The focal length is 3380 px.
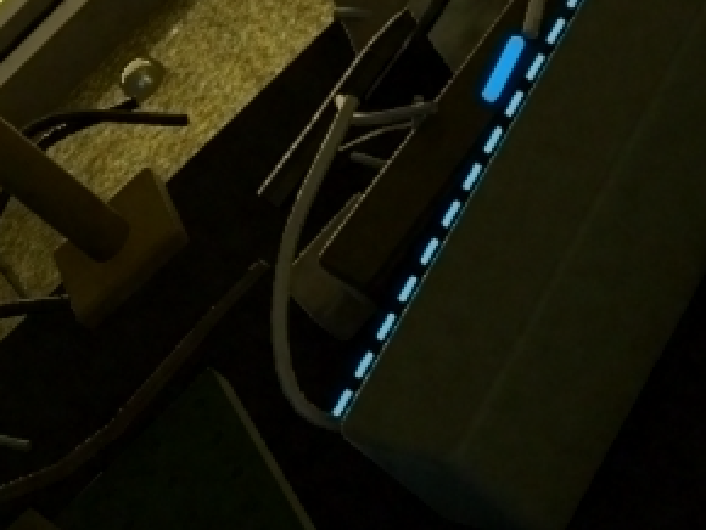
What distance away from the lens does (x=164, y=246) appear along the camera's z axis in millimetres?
1442

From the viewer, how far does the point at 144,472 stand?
135.2 cm

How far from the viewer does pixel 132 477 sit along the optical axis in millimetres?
1355

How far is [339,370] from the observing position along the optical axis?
1.327 m

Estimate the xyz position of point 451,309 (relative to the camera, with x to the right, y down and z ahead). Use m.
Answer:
(0.035, 0.016, 1.198)

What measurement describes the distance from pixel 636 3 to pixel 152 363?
298 millimetres

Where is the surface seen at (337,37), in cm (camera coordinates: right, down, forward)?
(-0.7, -9.8, 145.9)

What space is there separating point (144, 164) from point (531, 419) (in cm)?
178.3

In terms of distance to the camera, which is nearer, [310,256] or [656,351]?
[656,351]

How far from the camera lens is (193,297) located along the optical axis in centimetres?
142.0

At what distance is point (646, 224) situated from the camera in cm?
119.5

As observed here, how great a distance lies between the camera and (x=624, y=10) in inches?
48.38

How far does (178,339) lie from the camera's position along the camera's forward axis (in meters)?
1.411

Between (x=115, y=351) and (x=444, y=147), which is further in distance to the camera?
(x=115, y=351)

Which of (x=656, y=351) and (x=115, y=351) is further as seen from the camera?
(x=115, y=351)

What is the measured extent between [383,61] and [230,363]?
13.8 cm

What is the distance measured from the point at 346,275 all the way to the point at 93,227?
0.211 m

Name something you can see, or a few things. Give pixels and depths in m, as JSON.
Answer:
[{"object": "long grey box", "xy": [592, 137], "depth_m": 1.200}]
